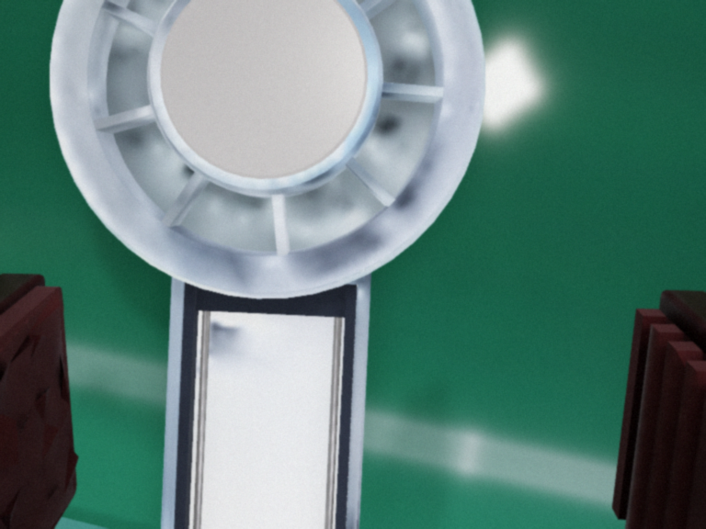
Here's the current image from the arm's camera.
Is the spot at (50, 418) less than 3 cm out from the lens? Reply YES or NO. NO.
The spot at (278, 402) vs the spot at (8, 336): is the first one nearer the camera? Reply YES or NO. NO.
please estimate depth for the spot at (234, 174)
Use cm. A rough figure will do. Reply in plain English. Looks like 10 cm.
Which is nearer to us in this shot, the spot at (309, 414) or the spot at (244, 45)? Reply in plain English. The spot at (244, 45), I think.
